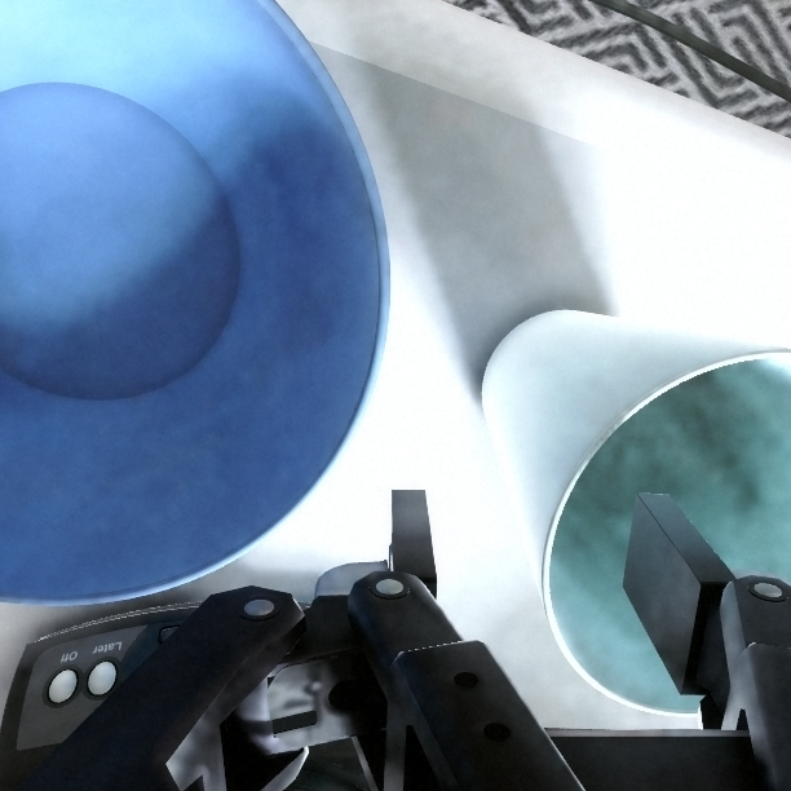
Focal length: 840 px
According to the wrist camera, point (530, 198) sits relative to the claw's center line at 5.6 cm up.
Measured left/right from the fingertips, point (229, 447) sits 7.8 cm left.
The z-distance from the camera to point (229, 447) is 26.5 cm.
Depth-wise, along the approach, point (530, 198) lies in front of the fingers by 13.2 cm.
